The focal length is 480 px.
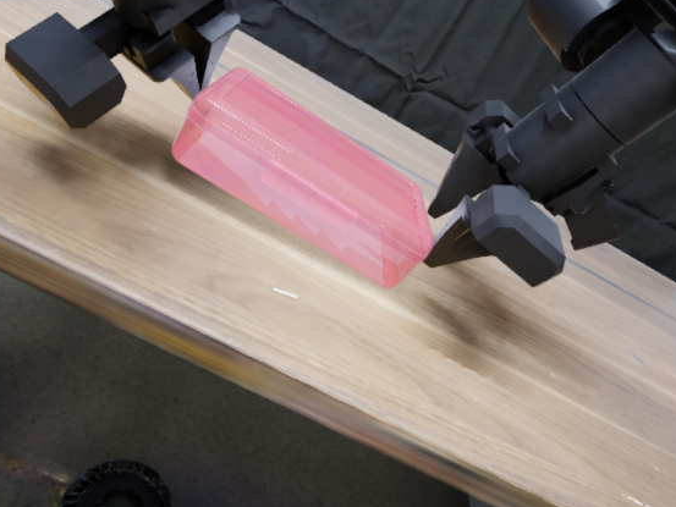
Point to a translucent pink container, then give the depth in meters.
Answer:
(241,127), 0.321 meters

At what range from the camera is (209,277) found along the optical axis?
291 millimetres

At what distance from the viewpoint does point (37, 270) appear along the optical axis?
0.245 metres

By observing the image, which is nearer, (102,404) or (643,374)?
(643,374)

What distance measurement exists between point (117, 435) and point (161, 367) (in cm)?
22.9

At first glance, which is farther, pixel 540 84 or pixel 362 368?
pixel 540 84

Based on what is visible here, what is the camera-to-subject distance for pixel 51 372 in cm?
112.8

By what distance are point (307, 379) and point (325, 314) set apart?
62mm

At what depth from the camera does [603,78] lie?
301mm

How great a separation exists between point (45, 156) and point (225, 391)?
114.1 centimetres

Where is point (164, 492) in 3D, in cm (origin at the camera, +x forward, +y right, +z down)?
(96.6, -34.5, 47.5)

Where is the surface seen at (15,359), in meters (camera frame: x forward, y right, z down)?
(1.104, -0.748, 0.246)

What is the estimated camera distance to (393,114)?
99.7cm

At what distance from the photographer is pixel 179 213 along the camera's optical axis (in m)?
0.327

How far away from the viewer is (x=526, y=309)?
506mm

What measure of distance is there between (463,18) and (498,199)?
77.1cm

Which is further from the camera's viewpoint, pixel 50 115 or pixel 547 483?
pixel 50 115

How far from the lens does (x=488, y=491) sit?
29.5cm
